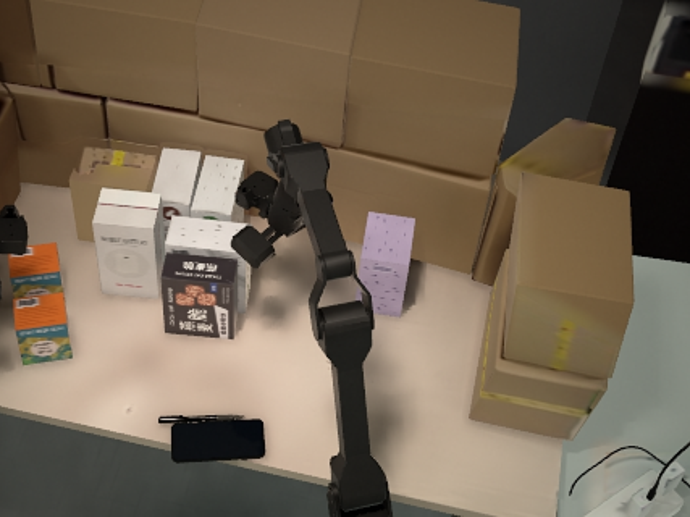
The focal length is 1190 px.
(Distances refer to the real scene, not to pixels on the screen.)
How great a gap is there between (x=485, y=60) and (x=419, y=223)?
0.344 metres

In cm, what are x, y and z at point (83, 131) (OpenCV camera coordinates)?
(-47.4, -23.0, 214.8)

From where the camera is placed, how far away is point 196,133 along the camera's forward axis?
6.926ft

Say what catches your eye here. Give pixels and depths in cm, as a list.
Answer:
- lilac dotted box (378,280): 205.1 cm
- orange teal drink box (33,336): 194.5 cm
- black snack box (209,285): 195.3 cm

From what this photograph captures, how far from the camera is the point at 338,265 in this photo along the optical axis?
1631 millimetres

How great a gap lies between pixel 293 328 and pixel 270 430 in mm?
214

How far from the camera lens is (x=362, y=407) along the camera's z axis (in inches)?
66.80

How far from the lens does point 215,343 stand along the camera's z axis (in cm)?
205.6

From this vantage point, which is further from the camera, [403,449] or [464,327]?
[464,327]

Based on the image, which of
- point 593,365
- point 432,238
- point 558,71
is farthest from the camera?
point 558,71

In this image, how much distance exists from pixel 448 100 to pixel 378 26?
17.2cm

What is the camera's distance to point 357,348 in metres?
1.660

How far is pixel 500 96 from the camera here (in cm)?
191.4

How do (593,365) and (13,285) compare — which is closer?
(593,365)

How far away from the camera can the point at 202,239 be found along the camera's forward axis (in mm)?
1990

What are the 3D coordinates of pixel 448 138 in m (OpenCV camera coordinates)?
(0.175, -0.203, 2.004)

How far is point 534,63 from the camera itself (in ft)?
10.294

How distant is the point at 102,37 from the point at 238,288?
18.96 inches
